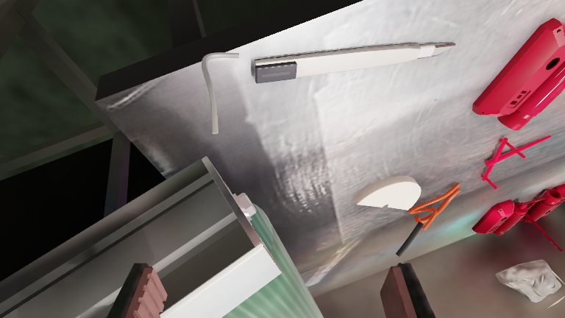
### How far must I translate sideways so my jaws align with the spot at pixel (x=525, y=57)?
Around 213 millimetres to the right.

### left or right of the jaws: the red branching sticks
Pretty sure it's right.

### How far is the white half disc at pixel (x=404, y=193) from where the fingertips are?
The gap is 296 millimetres.

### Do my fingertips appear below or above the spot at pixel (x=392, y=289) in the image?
In the image, the fingertips are above the spot at pixel (x=392, y=289).

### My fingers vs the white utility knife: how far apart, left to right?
Something like 65 millimetres to the right.

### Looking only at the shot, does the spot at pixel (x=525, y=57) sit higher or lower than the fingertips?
In the shot, the spot at pixel (x=525, y=57) appears higher than the fingertips.

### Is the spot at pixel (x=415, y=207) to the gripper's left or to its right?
It's right for the spot at pixel (x=415, y=207).

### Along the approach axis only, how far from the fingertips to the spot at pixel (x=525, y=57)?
Looks like 184 millimetres.

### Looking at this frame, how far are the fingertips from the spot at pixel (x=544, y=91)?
Distance is 310 millimetres.

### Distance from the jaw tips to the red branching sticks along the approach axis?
Estimated 225 millimetres.

